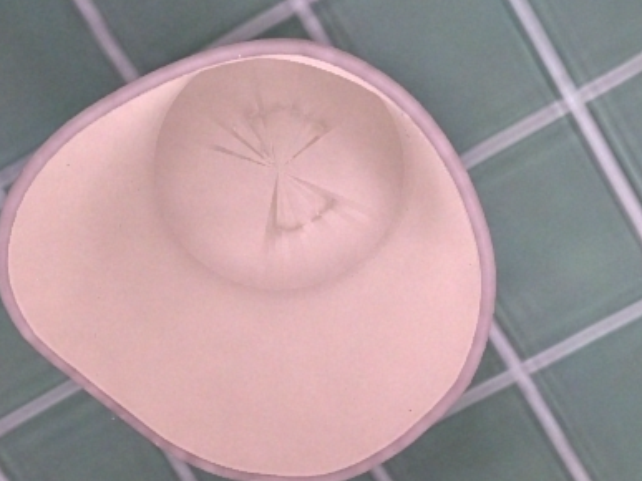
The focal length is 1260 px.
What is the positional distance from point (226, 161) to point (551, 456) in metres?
0.10

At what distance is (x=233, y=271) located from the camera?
270 millimetres

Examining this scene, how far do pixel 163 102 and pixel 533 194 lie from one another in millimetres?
82

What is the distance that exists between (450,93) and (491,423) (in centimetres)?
7.6

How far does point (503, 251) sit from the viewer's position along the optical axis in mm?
274

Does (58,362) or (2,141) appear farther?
(2,141)

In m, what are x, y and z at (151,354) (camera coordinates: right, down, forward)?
(-0.030, 0.020, 0.224)

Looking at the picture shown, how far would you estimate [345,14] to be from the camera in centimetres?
26.1

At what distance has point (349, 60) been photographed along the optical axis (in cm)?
18.4

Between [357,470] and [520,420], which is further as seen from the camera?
[520,420]

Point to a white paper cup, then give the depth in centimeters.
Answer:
(306, 315), 25.5 centimeters

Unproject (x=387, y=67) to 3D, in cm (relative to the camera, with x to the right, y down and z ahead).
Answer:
(1.4, -3.6, 26.4)

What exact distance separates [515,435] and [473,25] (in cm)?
9.2

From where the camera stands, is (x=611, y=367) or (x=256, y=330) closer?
(x=256, y=330)

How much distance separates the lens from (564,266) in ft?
0.90

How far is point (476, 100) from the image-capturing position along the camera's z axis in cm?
26.5

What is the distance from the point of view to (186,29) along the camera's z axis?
263 mm

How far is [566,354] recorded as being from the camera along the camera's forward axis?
28.0cm
